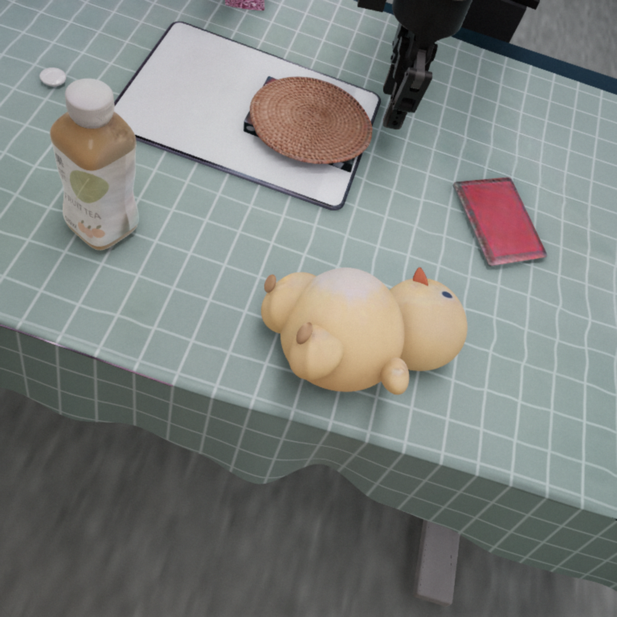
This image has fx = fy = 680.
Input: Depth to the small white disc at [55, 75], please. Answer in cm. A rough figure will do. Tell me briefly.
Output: It's 80 cm away.
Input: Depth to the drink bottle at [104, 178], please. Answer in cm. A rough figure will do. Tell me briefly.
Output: It's 61 cm away.
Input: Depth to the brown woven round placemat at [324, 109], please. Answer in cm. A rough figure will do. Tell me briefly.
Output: It's 84 cm away.
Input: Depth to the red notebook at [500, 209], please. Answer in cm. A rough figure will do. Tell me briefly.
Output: It's 83 cm away.
